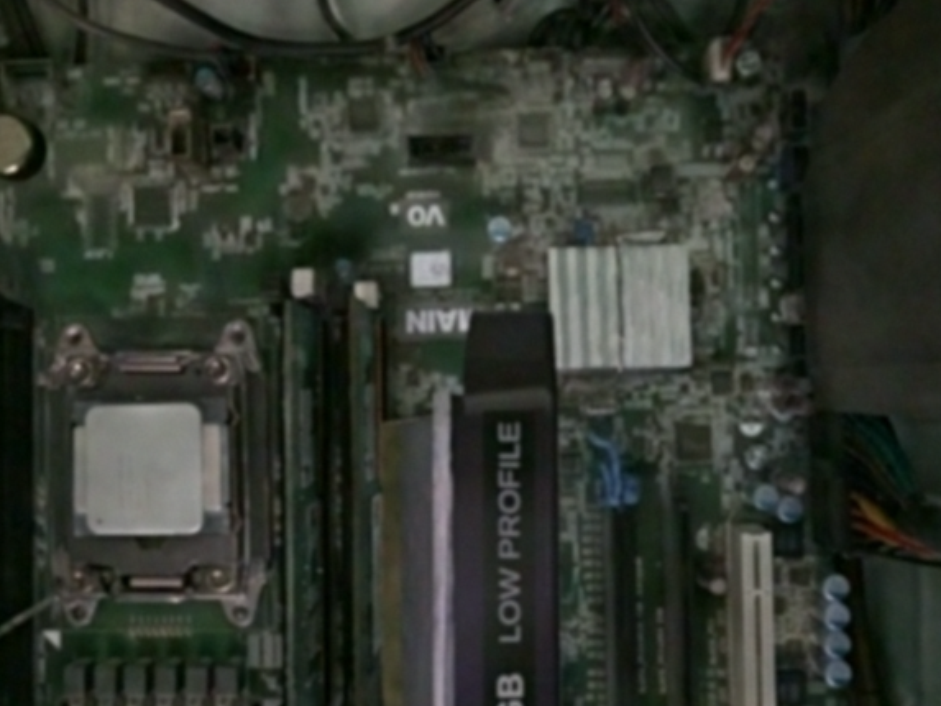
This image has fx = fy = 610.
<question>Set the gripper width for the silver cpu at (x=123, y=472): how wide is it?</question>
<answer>2.0 in.</answer>
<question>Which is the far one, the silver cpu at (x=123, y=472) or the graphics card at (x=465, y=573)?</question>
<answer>The silver cpu.</answer>
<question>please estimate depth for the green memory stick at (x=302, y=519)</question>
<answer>7.3 in.</answer>
